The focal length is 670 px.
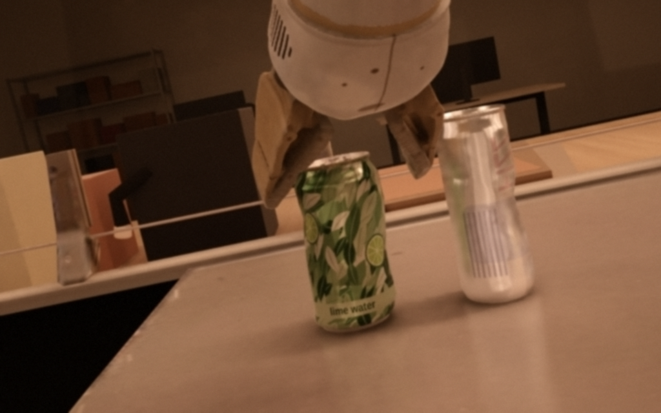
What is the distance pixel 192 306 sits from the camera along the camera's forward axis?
0.644 metres

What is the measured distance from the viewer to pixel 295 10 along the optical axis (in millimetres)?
318

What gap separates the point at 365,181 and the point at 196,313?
241 mm

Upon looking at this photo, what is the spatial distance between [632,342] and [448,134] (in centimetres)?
17.8

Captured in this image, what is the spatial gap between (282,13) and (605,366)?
247mm

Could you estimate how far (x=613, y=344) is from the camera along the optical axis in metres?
0.379

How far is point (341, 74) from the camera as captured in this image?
0.327m

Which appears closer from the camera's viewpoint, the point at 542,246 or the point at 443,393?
the point at 443,393

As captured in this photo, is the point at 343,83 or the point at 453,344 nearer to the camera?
the point at 343,83

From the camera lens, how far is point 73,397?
0.982 metres

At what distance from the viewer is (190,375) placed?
0.468 meters

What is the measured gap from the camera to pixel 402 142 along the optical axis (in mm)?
411

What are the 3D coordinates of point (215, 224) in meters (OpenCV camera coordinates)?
(-0.243, 0.039, 1.423)

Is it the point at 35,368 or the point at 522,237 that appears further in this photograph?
the point at 35,368

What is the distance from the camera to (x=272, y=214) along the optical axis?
5.233 feet

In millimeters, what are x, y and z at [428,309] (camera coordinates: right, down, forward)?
(73, 76, 498)

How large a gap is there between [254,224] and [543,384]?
1107 mm
